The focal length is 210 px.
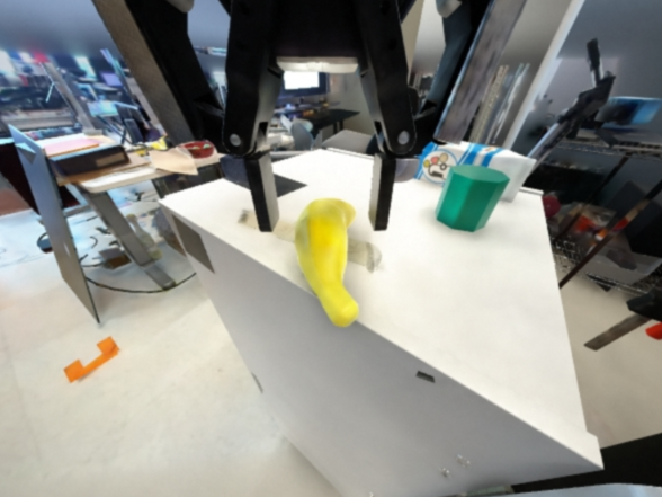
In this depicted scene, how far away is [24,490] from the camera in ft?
2.006

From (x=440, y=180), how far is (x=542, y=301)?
156 millimetres

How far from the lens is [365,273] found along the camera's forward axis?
0.124 meters

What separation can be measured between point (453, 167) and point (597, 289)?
1.833m

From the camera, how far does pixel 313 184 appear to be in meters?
0.232

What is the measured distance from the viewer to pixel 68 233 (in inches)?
33.30

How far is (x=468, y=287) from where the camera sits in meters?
0.116

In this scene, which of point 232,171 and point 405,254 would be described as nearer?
point 232,171

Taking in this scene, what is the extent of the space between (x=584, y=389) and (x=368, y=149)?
167.6cm

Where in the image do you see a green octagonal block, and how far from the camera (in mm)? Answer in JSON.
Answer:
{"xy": [470, 207], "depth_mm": 149}

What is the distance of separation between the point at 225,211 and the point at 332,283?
134 millimetres

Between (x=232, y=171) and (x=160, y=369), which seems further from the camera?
(x=160, y=369)

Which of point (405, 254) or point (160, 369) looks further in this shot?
point (160, 369)

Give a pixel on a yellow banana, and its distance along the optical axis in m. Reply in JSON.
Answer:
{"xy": [328, 271], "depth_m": 0.096}

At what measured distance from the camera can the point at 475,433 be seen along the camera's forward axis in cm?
8.6

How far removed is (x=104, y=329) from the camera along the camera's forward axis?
994 mm

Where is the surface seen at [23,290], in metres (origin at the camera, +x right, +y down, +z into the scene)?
(-1.619, 0.226, 1.176)

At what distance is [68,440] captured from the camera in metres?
0.694

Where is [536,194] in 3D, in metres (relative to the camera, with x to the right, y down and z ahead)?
(0.222, -0.057, 0.219)
